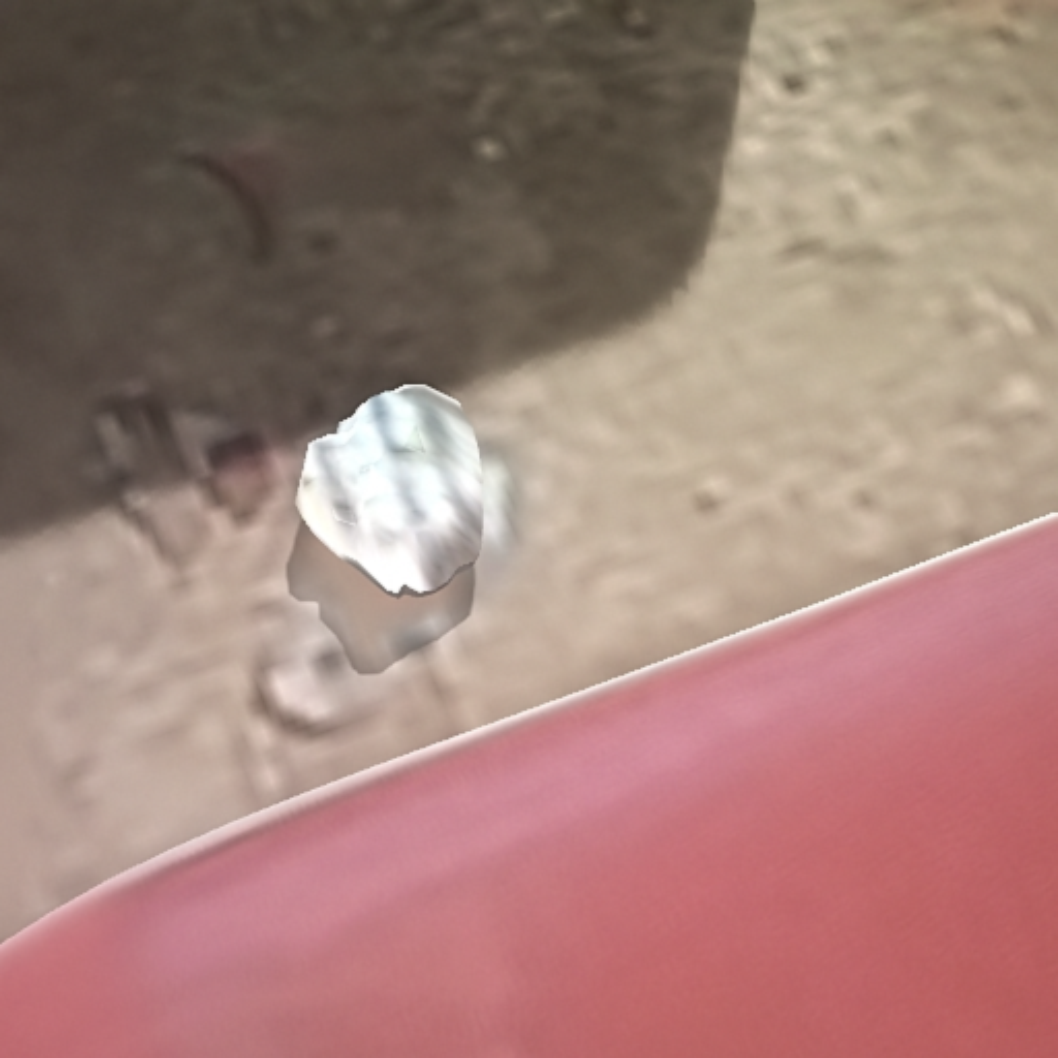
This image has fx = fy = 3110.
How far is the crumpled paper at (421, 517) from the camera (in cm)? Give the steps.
Actual size ≈ 7.6 cm
Edges: (350, 417), (460, 572)
Size in pixels = sqrt((460 - 350)^2 + (572 - 417)^2) = 190 px
Depth = focal length * actual size / size in pixels = 3110 * 7.6 / 190 = 124.4 cm
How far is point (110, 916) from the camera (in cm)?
106.1
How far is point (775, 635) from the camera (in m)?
1.120
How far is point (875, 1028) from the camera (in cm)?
103.2
